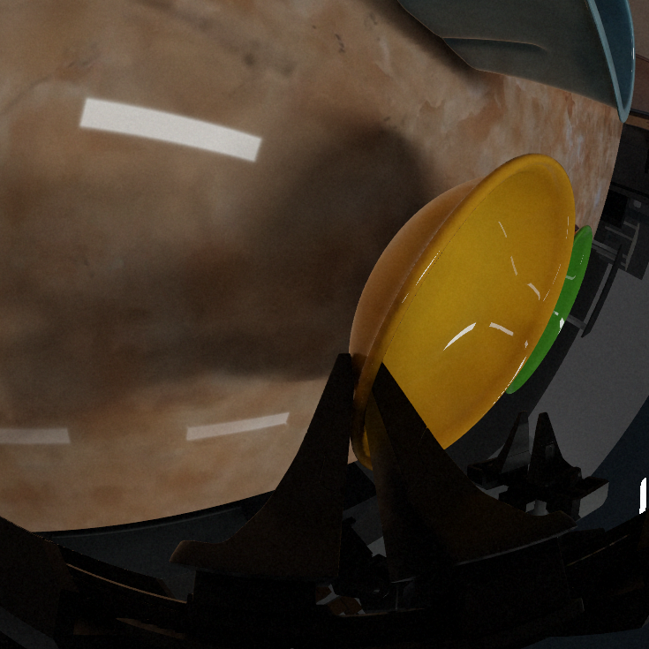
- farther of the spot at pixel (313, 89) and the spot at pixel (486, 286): The spot at pixel (486, 286)
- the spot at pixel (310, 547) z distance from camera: 4.9 cm
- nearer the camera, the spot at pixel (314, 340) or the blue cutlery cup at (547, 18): The blue cutlery cup at (547, 18)
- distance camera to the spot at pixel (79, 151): 7.9 cm
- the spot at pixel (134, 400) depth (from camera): 14.0 cm
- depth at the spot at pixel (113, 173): 9.0 cm
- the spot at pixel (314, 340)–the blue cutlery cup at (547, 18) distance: 19.2 cm
